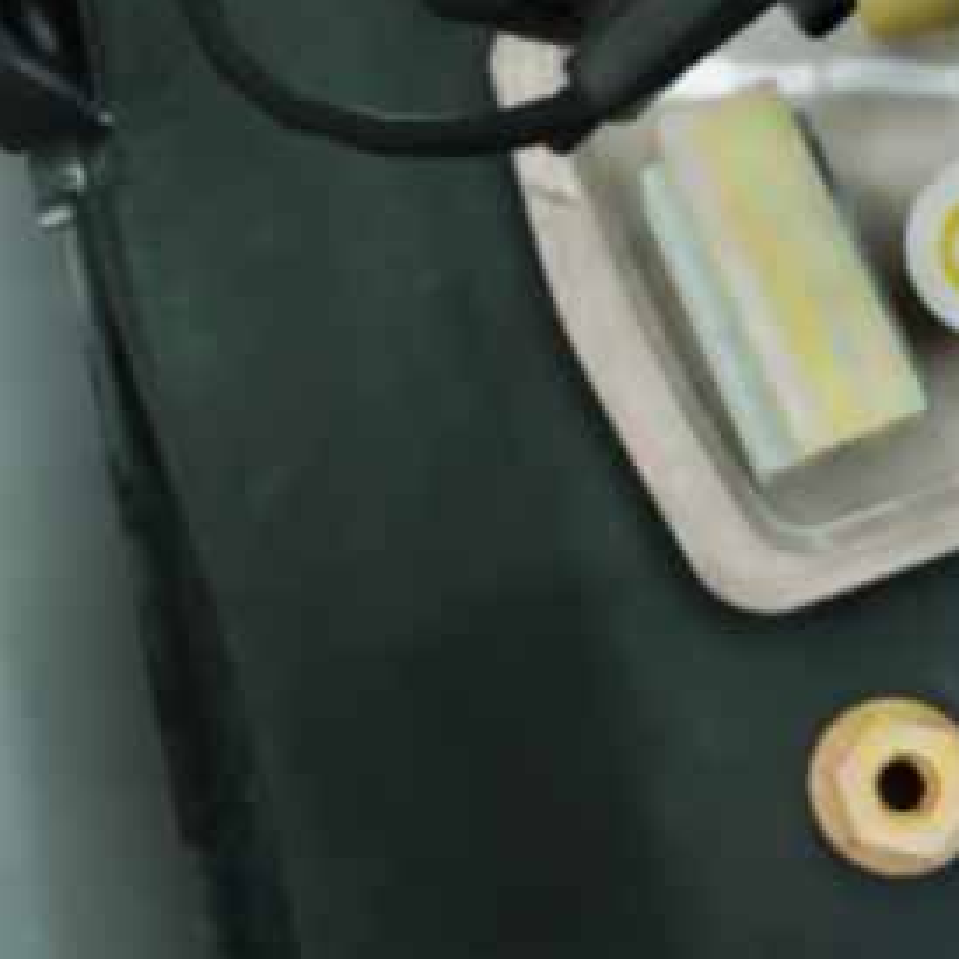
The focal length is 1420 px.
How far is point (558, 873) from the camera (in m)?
0.289
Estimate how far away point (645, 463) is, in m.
0.293
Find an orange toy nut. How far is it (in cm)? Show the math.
Position in the image: (929, 729)
Opposite edges: (896, 700), (896, 875)
Span in the image = 875 - 700 = 175 px
True span ≈ 3.4 cm
Depth = focal length × true span / span in the image = 1420 × 3.4 / 175 = 27.6 cm
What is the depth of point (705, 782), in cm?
29.0
